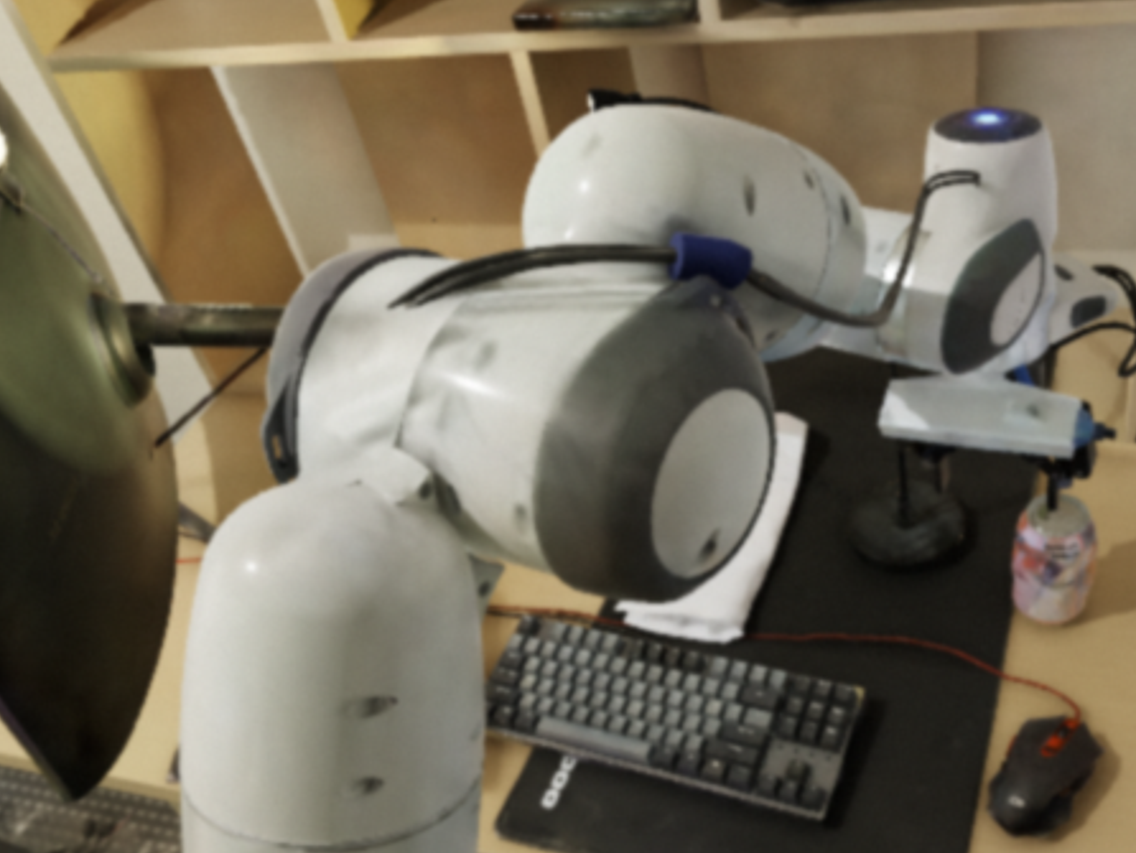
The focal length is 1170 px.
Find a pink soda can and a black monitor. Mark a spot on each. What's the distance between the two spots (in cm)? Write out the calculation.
Pink soda can: at (1058, 551), depth ≈ 102.9 cm
Black monitor: at (39, 436), depth ≈ 93.2 cm
Difference across the image ≈ 85.1 cm
Depth difference = 102.9 - 93.2 = 9.7 cm
Distance = √(difference across the image² + depth difference²) = √(85.1² + 9.7²) = 85.7 cm
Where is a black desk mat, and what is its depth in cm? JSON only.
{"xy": [615, 821], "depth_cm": 103.0}
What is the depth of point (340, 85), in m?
1.57
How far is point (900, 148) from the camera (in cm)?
134.7
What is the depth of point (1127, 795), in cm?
96.5
